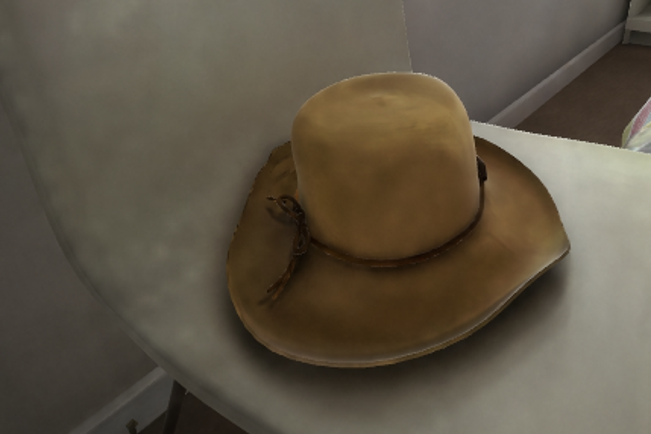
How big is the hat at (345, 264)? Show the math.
True span ≈ 24.3 cm
Endpoints: (264, 344), (479, 136)
Apparent span = √((479 − 264)² + (344 − 136)²) = 299 px
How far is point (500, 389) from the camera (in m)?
0.325
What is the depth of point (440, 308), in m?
0.367
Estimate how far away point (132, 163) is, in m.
0.403
